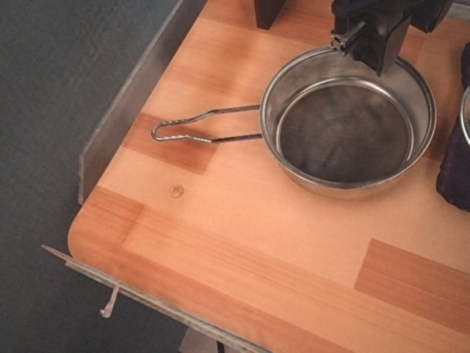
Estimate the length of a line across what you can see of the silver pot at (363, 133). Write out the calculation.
True size ≈ 7.7 cm
Edges: (286, 175), (305, 52)
Size in pixels = sqrt((305 - 286)^2 + (175 - 52)^2) = 124 px
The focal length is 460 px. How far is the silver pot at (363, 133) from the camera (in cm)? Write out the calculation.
Distance from the camera = focal length * true size / size in pixels = 460 * 7.7 / 124 = 28.6 cm
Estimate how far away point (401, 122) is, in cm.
27.9
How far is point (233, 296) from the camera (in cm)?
25.0
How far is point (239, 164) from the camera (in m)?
0.285
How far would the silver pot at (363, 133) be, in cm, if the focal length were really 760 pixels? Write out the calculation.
Distance from the camera = focal length * true size / size in pixels = 760 * 7.7 / 124 = 47.2 cm
